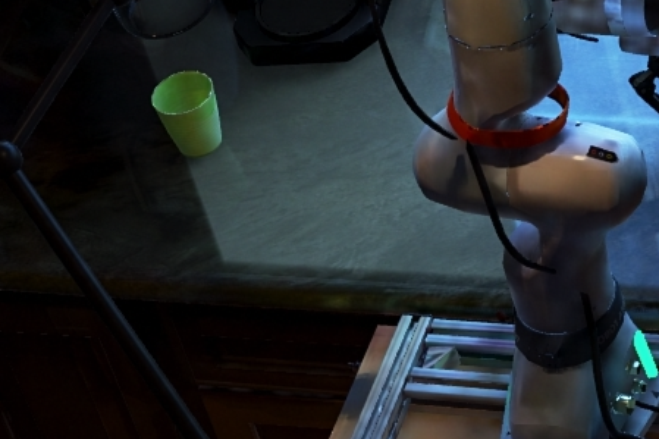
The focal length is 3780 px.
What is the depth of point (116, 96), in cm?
469.4
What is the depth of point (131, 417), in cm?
466.9
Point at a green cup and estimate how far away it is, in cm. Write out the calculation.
Pixel: (182, 93)
Edge pixels: (173, 75), (212, 152)
Span in pixels = √((212 - 173)² + (152 - 75)²) = 86 px
Physical span ≈ 10.5 cm
Depth = focal length × physical span / span in pixels = 3780 × 10.5 / 86 = 461.5 cm
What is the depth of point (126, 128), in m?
4.645
